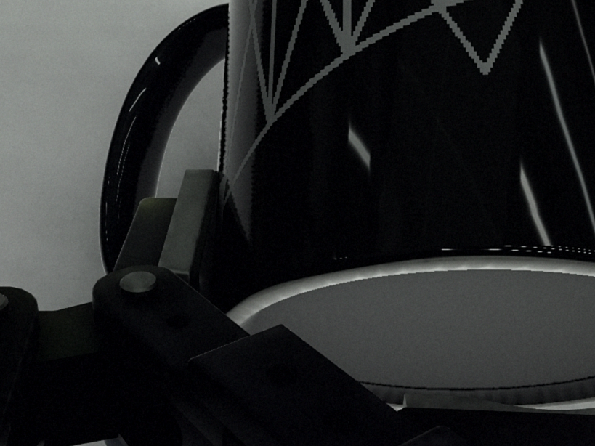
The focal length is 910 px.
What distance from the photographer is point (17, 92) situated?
0.904 feet

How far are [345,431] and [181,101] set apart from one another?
5.53 inches

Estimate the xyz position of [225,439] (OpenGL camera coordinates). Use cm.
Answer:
(-0.8, -2.3, -9.5)

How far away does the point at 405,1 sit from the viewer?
0.418ft

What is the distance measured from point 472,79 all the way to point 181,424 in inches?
2.27

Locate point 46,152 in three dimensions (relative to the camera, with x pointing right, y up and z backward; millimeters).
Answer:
(-77, 22, -273)

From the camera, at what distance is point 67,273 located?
0.27 metres

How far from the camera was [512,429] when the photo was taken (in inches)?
3.80

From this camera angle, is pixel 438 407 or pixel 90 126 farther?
pixel 90 126

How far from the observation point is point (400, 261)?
0.11m

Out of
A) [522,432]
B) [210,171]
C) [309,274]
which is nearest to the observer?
[522,432]

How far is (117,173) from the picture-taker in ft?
0.66

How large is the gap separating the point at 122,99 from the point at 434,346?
0.15 m

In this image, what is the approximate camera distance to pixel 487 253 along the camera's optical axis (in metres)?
0.11

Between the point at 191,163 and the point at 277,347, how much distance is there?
0.18 metres

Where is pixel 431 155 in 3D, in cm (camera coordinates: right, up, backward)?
(1.7, 0.9, -11.7)

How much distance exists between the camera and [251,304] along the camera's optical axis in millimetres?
129

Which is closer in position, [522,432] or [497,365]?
[522,432]

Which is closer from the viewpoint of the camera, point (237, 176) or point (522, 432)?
point (522, 432)

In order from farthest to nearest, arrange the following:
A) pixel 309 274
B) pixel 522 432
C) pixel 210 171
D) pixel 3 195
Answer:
pixel 3 195, pixel 210 171, pixel 309 274, pixel 522 432

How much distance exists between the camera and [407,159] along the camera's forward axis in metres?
0.12

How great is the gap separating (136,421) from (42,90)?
0.18 meters

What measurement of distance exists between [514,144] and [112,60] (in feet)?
0.61
